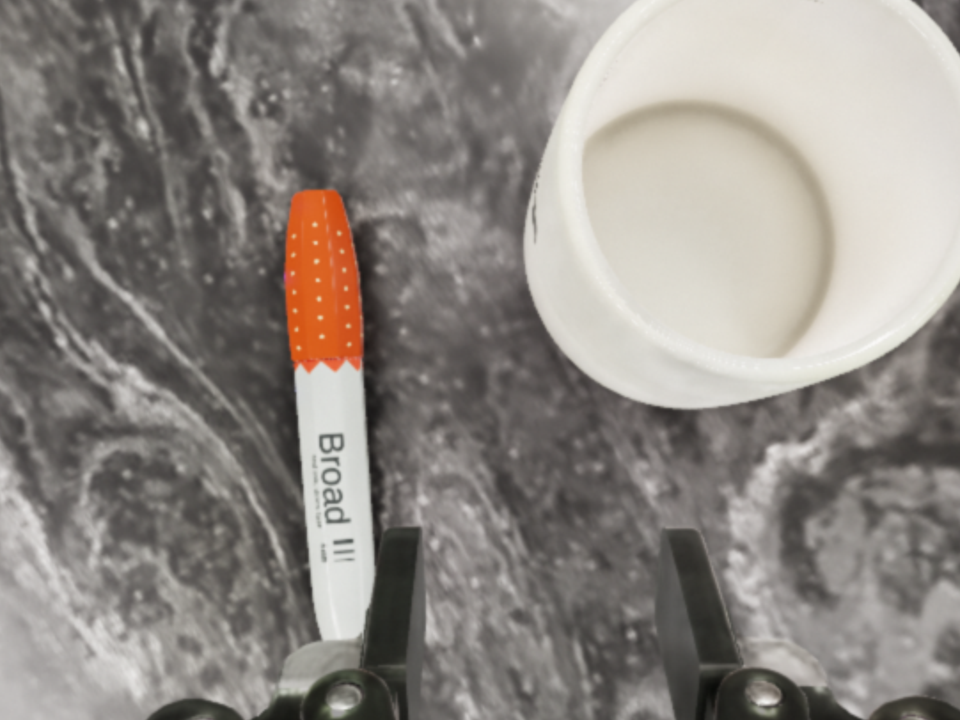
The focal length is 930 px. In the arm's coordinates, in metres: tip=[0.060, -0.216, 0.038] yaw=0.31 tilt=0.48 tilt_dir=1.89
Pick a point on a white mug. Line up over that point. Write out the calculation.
White mug: at (669, 195)
Where the gripper would land: (529, 496)
Error right in the image ~ 0.044 m
Error up in the image ~ 0.094 m
Image right, in the arm's axes = (cos(yaw), sin(yaw)) = (cos(0.31), sin(0.31)) = (0.952, 0.305)
Image up, in the arm's axes = (-sin(yaw), cos(yaw)) = (-0.305, 0.952)
Move = error right * image right + error up * image up = 0.044 * (0.952, 0.305) + 0.094 * (-0.305, 0.952) = (0.013, 0.103) m
Goal = tip + move = (0.060, -0.216) + (0.013, 0.103) = (0.073, -0.113) m
Distance to move = sqrt(0.013**2 + 0.103**2) = 0.104 m
Lined up already (within 0.02 m)? 0.104 >= 0.02, so no
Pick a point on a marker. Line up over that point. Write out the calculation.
Marker: at (323, 451)
Where the gripper would land: (529, 496)
Error right in the image ~ -0.062 m
Error up in the image ~ 0.016 m
Image right, in the arm's axes = (cos(yaw), sin(yaw)) = (cos(0.31), sin(0.31)) = (0.952, 0.305)
Image up, in the arm's axes = (-sin(yaw), cos(yaw)) = (-0.305, 0.952)
Move = error right * image right + error up * image up = -0.062 * (0.952, 0.305) + 0.016 * (-0.305, 0.952) = (-0.064, -0.004) m
Goal = tip + move = (0.060, -0.216) + (-0.064, -0.004) = (-0.004, -0.220) m
Distance to move = sqrt((-0.064)**2 + (-0.004)**2) = 0.064 m
Lined up already (within 0.02 m)? 0.064 >= 0.02, so no
